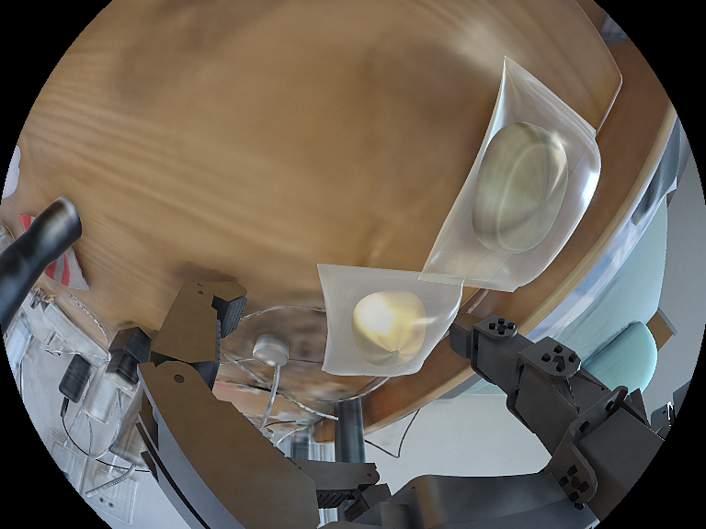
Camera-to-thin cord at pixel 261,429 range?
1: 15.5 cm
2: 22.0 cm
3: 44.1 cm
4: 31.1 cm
1

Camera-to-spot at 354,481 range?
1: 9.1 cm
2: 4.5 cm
1

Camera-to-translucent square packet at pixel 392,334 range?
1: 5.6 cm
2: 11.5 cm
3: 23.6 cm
2

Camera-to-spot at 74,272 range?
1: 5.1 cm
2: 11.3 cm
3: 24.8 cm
2

